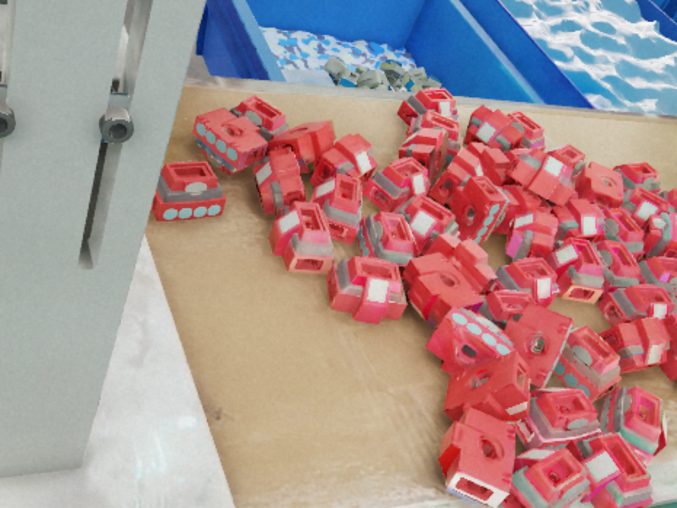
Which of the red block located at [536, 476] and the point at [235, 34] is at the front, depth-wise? The red block located at [536, 476].
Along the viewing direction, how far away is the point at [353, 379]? Around 19.5 inches.
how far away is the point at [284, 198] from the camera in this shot Around 22.2 inches.
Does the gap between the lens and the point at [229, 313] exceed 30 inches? No.
